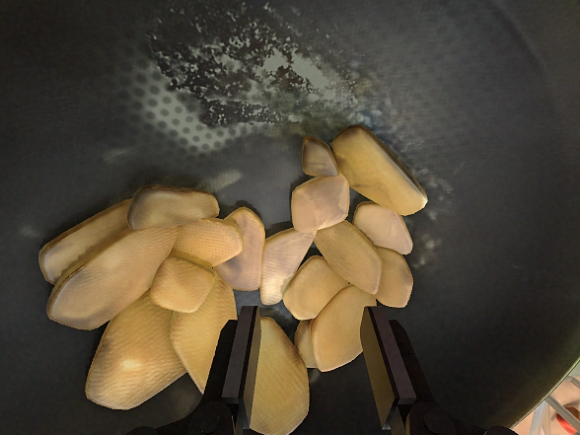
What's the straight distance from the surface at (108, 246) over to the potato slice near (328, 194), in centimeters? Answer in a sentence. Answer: They're about 12.4cm apart.
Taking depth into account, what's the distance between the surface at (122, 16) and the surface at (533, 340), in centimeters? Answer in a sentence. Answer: My estimate is 25.3cm.
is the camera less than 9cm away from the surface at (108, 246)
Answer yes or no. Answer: No
